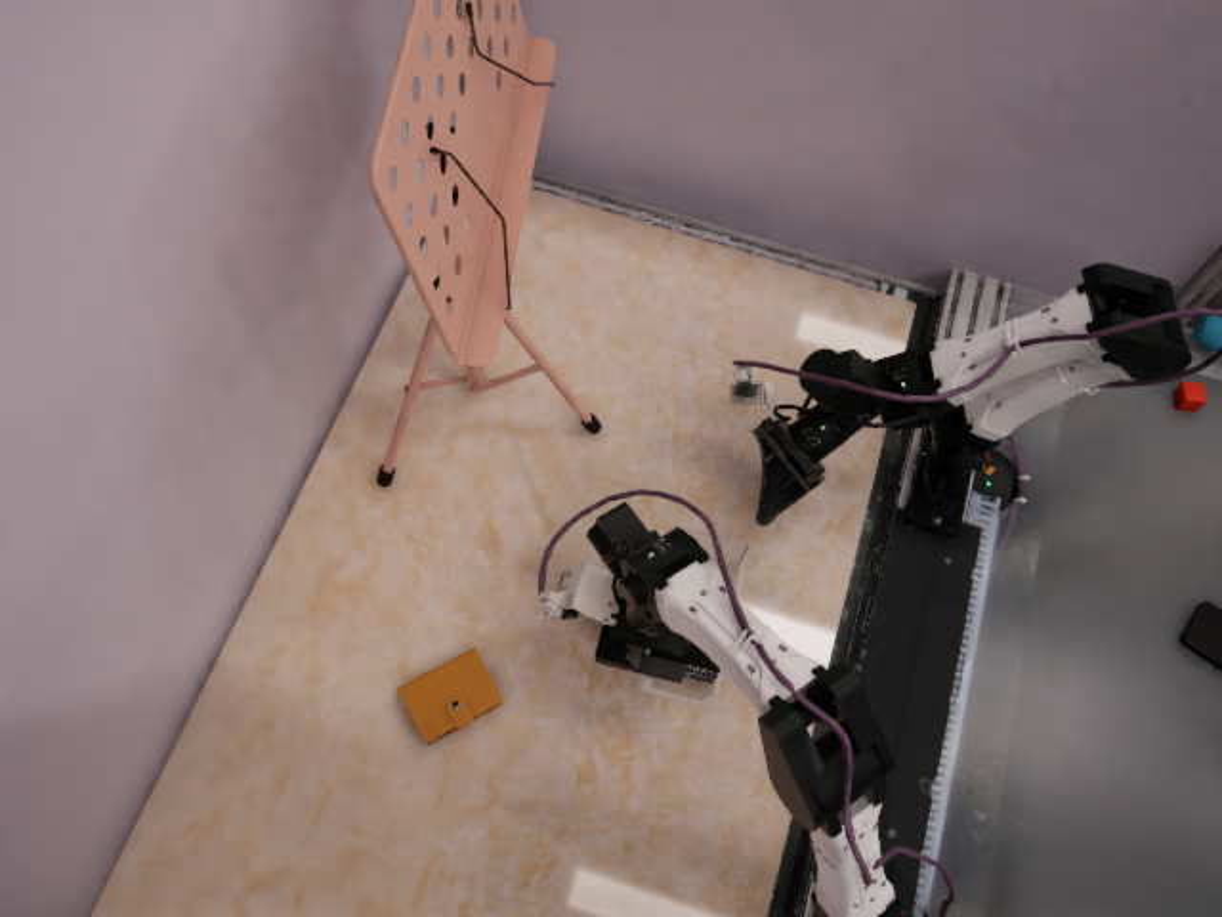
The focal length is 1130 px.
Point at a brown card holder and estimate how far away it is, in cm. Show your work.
Location: (430, 713)
Edge pixels: (412, 718), (490, 676)
Size in the image = √((490 - 412)² + (718 - 676)²) = 89 px
True size ≈ 10.2 cm
Distance from the camera = focal length · true size / size in the image = 1130 · 10.2 / 89 = 129.5 cm
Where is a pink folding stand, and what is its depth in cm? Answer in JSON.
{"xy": [501, 159], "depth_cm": 113.5}
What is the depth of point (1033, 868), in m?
1.296
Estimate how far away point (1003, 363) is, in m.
1.184
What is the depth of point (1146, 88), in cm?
127.1
